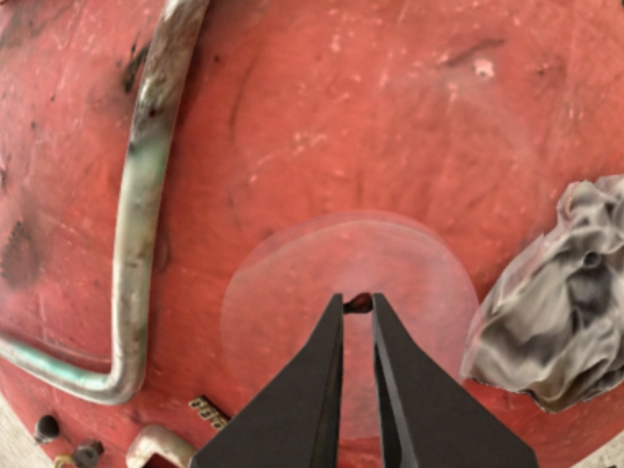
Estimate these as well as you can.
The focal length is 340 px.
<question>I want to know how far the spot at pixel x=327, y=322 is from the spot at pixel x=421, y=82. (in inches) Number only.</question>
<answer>5</answer>
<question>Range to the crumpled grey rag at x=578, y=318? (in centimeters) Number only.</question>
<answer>15</answer>
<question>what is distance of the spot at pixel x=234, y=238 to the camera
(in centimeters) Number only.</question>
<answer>18</answer>
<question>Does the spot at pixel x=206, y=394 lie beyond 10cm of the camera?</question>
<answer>yes</answer>
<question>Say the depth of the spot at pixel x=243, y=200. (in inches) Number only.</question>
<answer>7</answer>
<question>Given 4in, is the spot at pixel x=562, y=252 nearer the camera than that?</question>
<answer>no</answer>
